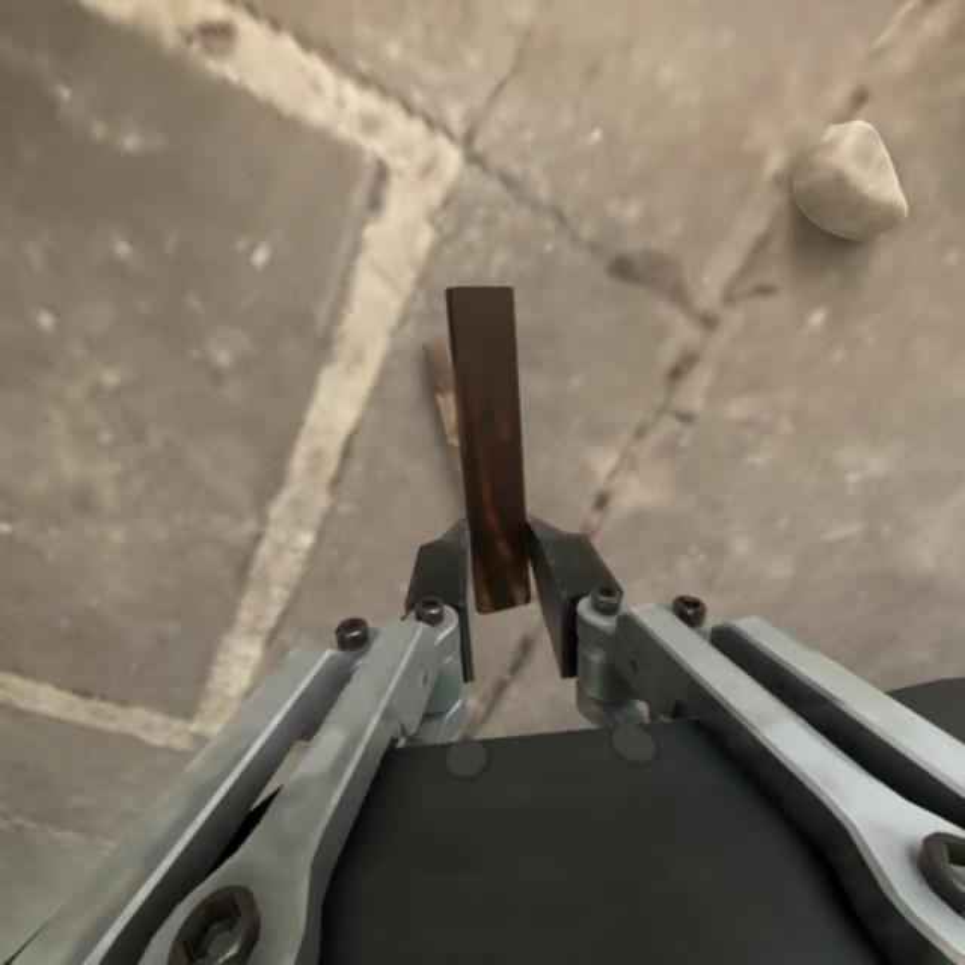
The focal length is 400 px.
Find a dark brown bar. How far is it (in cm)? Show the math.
Position in the image: (495, 386)
Endpoints: (478, 286), (497, 611)
Apparent size = sqrt((497 - 478)^2 + (611 - 286)^2) = 326 px
True size ≈ 10.0 cm
Depth = focal length * true size / apparent size = 400 * 10.0 / 326 = 12.3 cm
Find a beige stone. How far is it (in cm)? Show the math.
Position in the image: (863, 189)
Endpoints: (824, 129), (865, 239)
Apparent size = sqrt((865 - 824)^2 + (239 - 129)^2) = 117 px
True size ≈ 4.9 cm
Depth = focal length * true size / apparent size = 400 * 4.9 / 117 = 16.8 cm
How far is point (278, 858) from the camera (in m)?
0.03
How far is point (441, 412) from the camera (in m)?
0.19
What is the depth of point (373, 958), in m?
0.03
